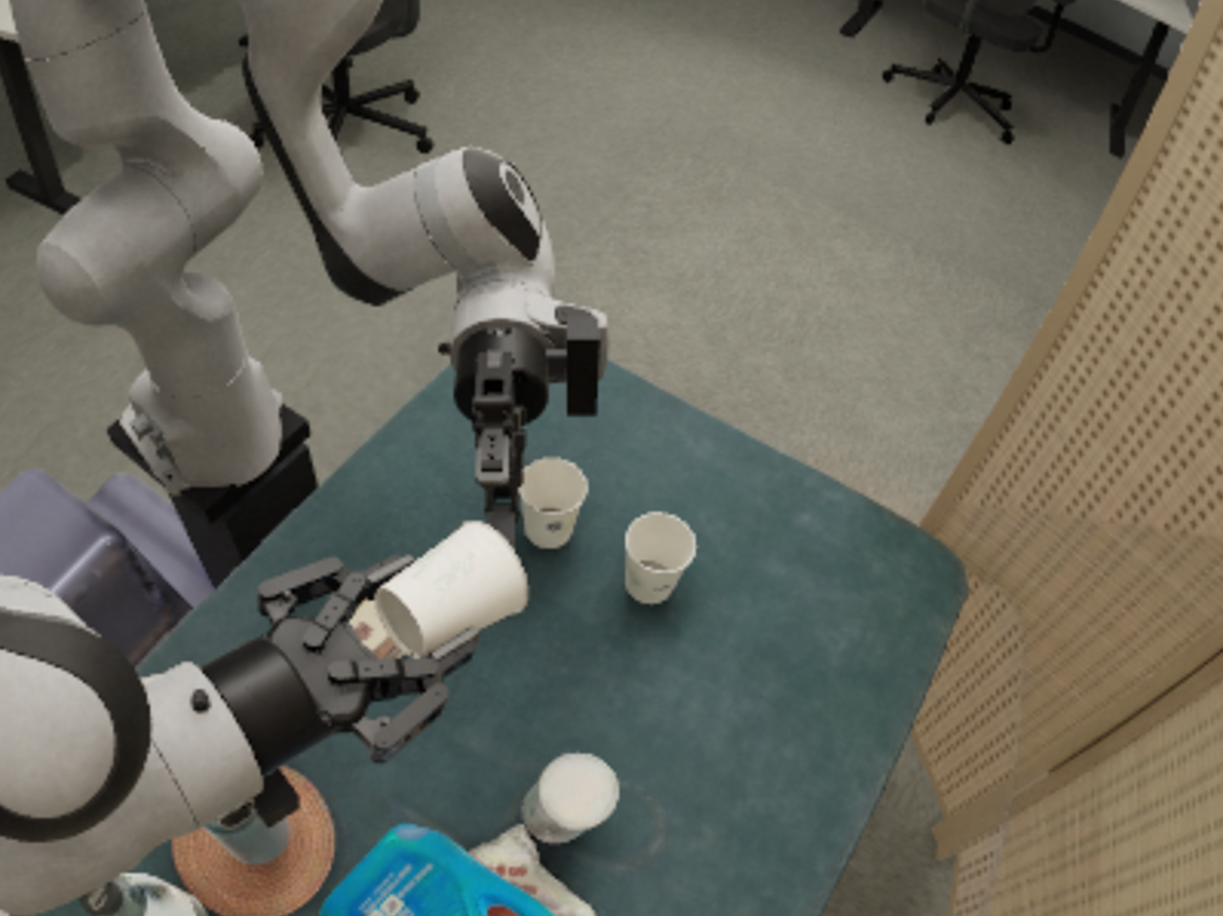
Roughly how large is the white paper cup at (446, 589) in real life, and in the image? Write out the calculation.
Real size ≈ 10.1 cm
Edges: (383, 621), (517, 554)
Apparent size = √((517 - 383)² + (621 - 554)²) = 150 px
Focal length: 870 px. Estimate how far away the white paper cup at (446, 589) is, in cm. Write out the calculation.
Distance = focal length × real size / apparent size = 870 × 10.1 / 150 = 58.6 cm
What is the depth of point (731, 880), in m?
0.745
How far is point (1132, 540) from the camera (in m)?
0.936
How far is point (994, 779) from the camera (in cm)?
127.5
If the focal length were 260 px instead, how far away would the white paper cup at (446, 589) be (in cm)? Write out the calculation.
Distance = focal length × real size / apparent size = 260 × 10.1 / 150 = 17.5 cm
